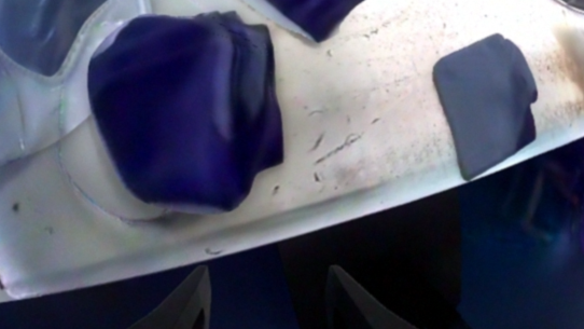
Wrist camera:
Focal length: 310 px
In the photo, point column 316, row 7 is found to the right of the gripper.
The separation between the fingertips and point column 0, row 135 measures 39.0 cm.
The remaining forward travel before the fingers are even with point column 316, row 7 is 28.7 cm.
In the wrist camera image, the vertical offset of point column 316, row 7 from the gripper's pointing line is 11.3 cm up.
